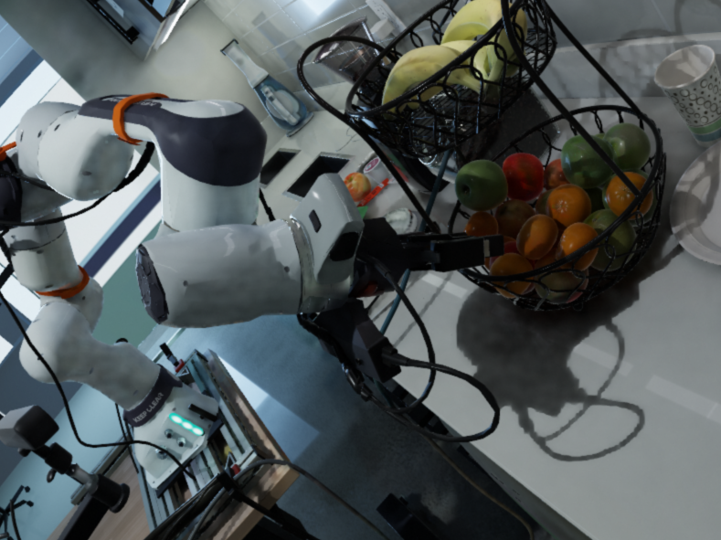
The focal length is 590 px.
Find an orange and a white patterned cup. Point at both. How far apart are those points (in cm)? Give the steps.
Orange: pixel (534, 234), depth ~ 64.1 cm
White patterned cup: pixel (688, 85), depth ~ 61.6 cm
Offset across the image ~ 26.8 cm
Depth offset = 64.1 - 61.6 = 2.5 cm
Straight-line distance = sqrt(offset across the image**2 + depth offset**2) = sqrt(26.8**2 + 2.5**2) = 26.9 cm
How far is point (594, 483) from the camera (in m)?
0.497
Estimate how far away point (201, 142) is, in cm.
49.1
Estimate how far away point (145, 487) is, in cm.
109.9
